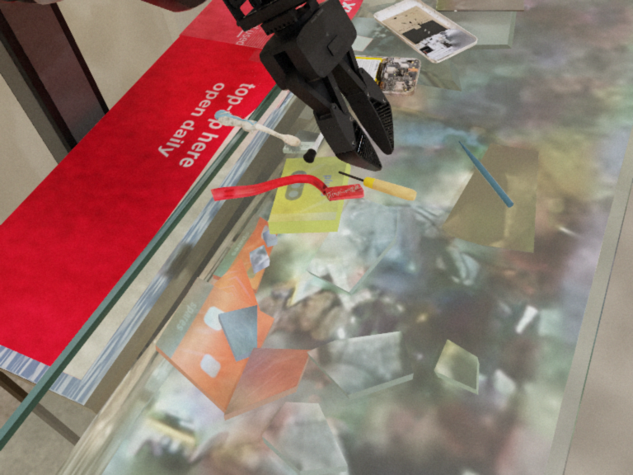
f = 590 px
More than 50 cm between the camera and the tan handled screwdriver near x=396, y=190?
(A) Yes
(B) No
A
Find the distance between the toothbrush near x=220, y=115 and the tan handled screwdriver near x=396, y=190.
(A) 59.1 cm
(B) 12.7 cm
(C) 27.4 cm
C
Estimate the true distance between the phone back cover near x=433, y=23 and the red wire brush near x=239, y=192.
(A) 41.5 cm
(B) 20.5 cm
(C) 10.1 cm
A
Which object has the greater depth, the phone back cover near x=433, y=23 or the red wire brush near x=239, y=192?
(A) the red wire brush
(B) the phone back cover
B
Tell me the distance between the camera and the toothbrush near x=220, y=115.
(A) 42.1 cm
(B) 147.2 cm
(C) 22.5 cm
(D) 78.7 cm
D
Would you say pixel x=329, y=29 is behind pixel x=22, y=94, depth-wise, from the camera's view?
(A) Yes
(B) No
B
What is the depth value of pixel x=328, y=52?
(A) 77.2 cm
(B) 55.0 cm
B
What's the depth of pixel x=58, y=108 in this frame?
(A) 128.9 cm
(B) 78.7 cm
A
